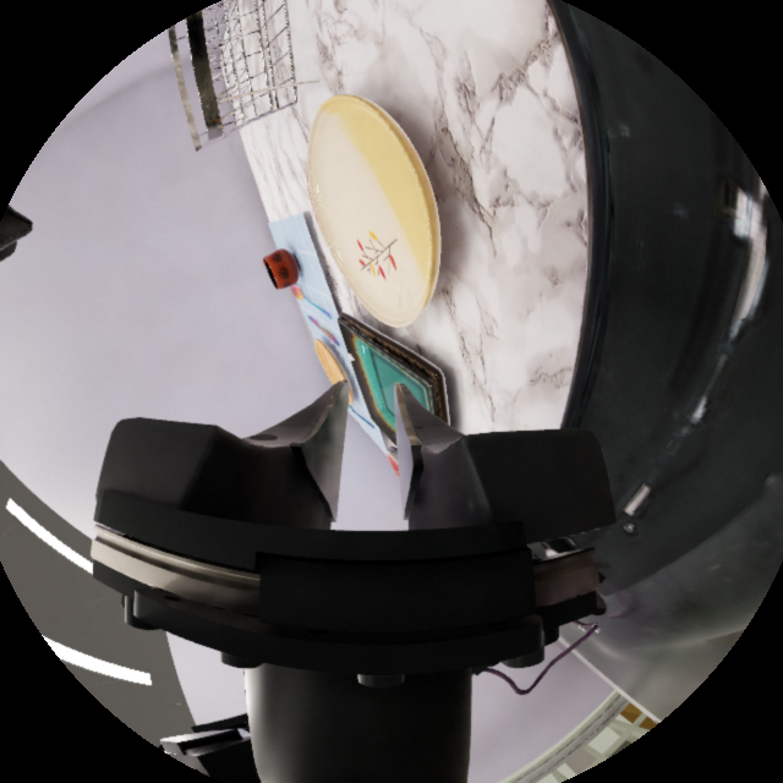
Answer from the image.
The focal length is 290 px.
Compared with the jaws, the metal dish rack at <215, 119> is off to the left.
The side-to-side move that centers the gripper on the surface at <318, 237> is 4 in to the left.
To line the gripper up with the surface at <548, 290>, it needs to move 4 in to the right.
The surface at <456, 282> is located 4 in from the end effector's fingertips.
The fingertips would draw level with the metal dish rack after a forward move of 7 in.
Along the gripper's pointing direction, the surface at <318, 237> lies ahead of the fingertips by 12 in.
